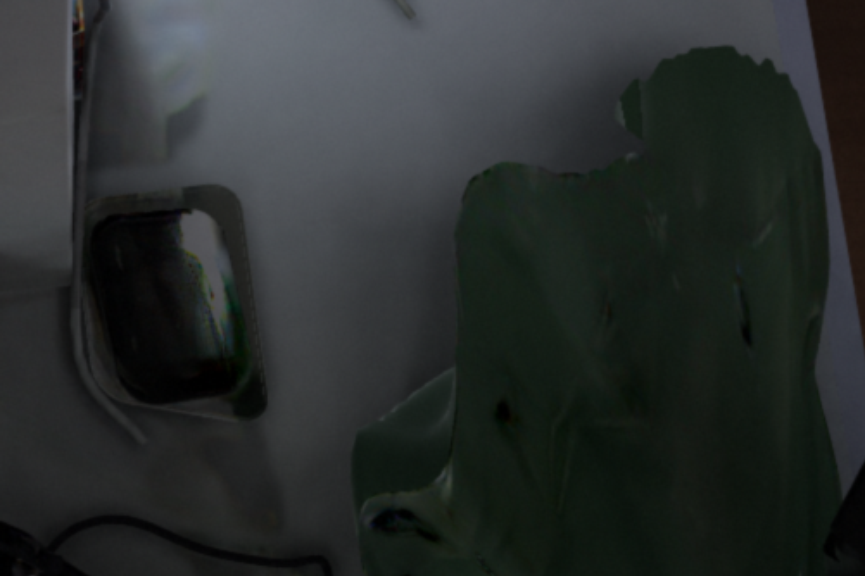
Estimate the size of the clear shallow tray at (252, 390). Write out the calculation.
Physical size ≈ 11.5 cm
Edges: (156, 189), (184, 413)
Size in pixels = √((184 − 156)² + (413 − 189)²) = 226 px
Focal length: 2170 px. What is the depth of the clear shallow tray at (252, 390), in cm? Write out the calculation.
Distance from the camera = focal length × physical size ÷ size in pixels = 2170 × 11.5 ÷ 226 = 110.4 cm
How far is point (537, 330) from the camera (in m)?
0.978
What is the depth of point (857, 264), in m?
1.990
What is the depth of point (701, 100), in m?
1.070
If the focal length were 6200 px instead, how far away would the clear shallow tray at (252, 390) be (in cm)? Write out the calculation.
Distance from the camera = focal length × physical size ÷ size in pixels = 6200 × 11.5 ÷ 226 = 315.5 cm
